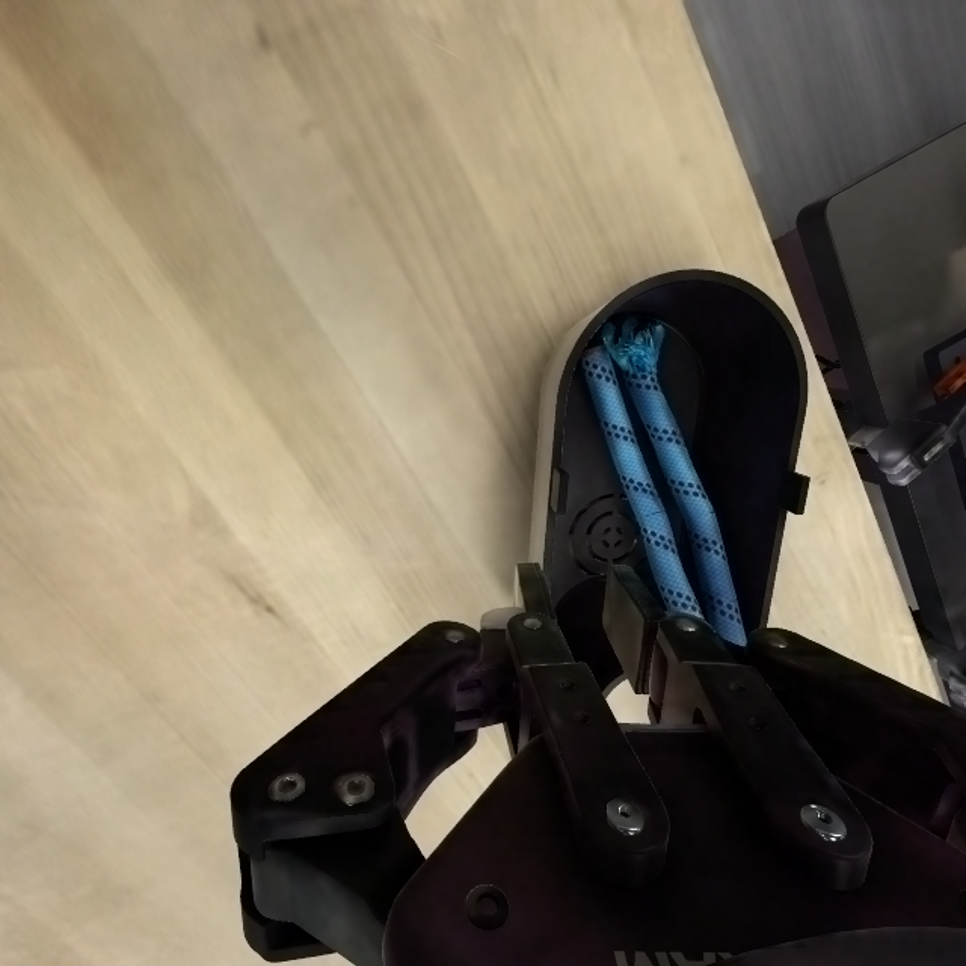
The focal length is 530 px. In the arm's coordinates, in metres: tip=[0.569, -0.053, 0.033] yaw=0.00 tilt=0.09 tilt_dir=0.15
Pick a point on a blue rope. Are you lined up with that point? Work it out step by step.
Blue rope: pixel (631, 470)
Where the gripper would land: (549, 555)
Error right in the picture ≈ 0.041 m
Error up in the picture ≈ 0.028 m
Picture right, in the arm's axes = (cos(yaw), sin(yaw)) = (cos(0.00), sin(0.00)) = (1.000, 0.000)
Picture up, in the arm's axes = (-sin(yaw), cos(yaw)) = (0.000, 1.000)
Move = error right × picture right + error up × picture up = 0.041 × (1.000, 0.000) + 0.028 × (0.000, 1.000) = (0.041, 0.028) m
New position = tip + move = (0.569, -0.053) + (0.041, 0.028) = (0.610, -0.025) m
Length of the move = √(0.041² + 0.028²) = 0.050 m
Lined up (within 0.02 m)? 0.050 ≥ 0.02, so no
